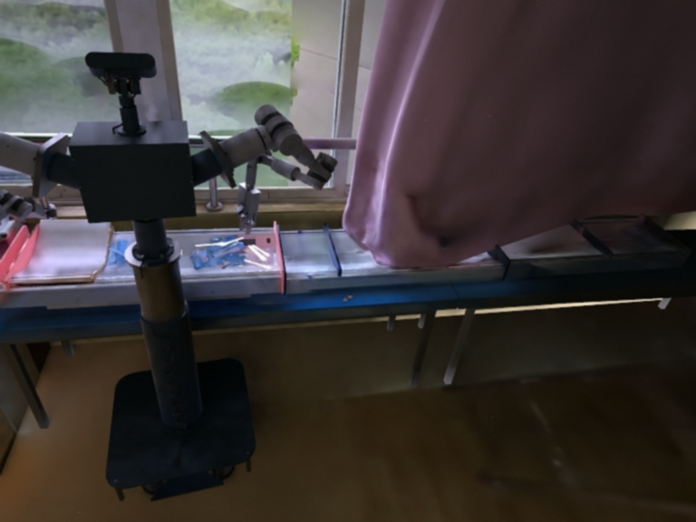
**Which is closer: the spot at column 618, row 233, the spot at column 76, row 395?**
the spot at column 76, row 395

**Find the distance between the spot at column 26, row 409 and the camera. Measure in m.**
2.1 m

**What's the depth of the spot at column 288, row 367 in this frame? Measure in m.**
2.5 m

